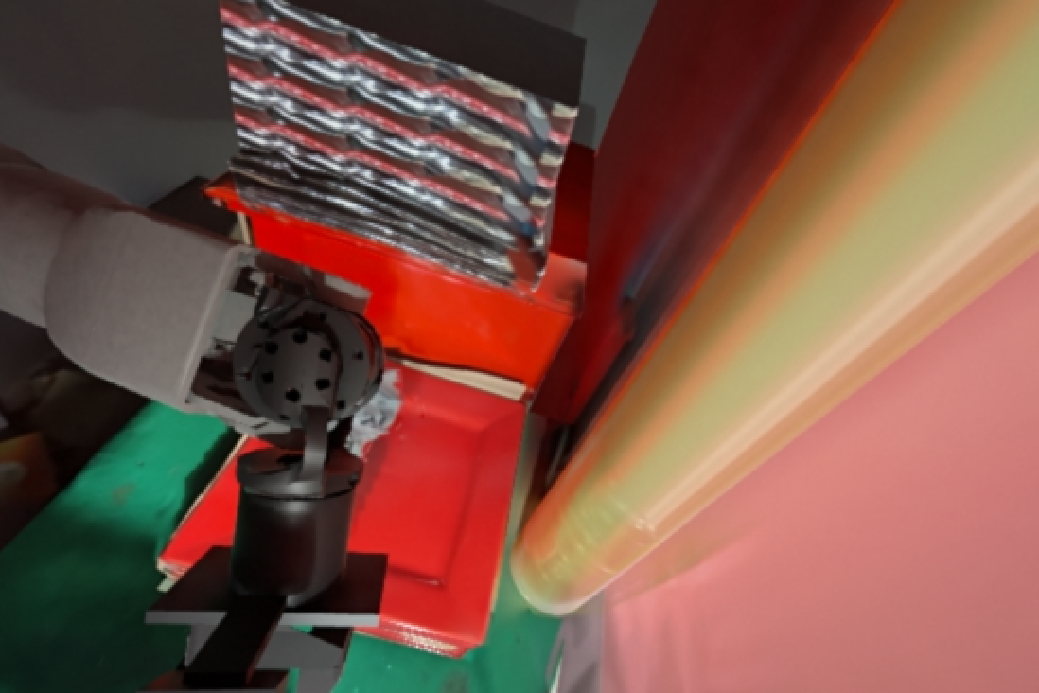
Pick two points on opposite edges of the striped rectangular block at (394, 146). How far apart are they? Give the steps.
True span ≈ 23.9 cm
Edge pixels: (231, 91), (550, 200)
Apparent span = √((550 - 231)² + (200 - 91)²) = 337 px
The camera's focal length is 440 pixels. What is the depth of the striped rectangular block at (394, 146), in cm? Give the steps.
Distance = focal length × true span / apparent span = 440 × 23.9 / 337 = 31.2 cm
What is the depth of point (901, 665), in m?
0.208
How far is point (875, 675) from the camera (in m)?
0.218
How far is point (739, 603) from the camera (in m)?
0.323
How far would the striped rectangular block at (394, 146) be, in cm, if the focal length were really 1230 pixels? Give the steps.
Distance = focal length × true span / apparent span = 1230 × 23.9 / 337 = 87.2 cm
